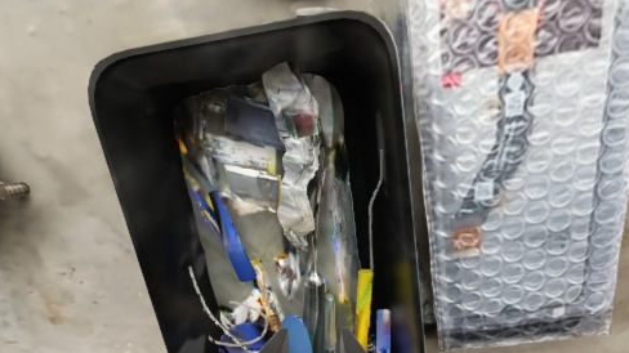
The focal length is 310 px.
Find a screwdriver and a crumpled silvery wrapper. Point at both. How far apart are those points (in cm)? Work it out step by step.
Screwdriver: at (313, 325), depth ~ 16.5 cm
Crumpled silvery wrapper: at (306, 126), depth ~ 13.3 cm
Difference across the image ~ 9.5 cm
Depth difference = 16.5 - 13.3 = 3.2 cm
Total distance = sqrt(difference across the image**2 + depth difference**2) = sqrt(9.5**2 + 3.2**2) = 10.0 cm
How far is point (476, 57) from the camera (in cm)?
12.5
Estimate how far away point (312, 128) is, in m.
0.134
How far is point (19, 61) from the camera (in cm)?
15.1
